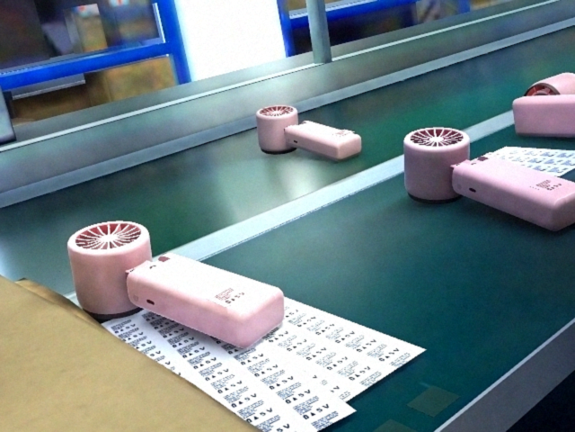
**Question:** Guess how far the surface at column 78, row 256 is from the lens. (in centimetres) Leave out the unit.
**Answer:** 49.6

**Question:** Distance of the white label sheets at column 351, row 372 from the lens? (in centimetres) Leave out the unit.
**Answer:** 38.9

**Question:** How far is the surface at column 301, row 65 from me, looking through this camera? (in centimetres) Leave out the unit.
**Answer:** 210.2

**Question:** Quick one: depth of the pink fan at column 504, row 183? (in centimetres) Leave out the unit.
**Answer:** 56.0

